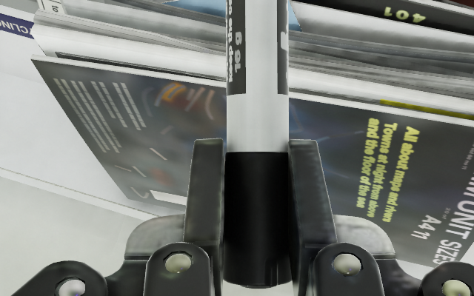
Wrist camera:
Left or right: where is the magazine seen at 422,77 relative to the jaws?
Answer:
right
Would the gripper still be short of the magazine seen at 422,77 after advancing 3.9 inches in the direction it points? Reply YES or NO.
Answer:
YES
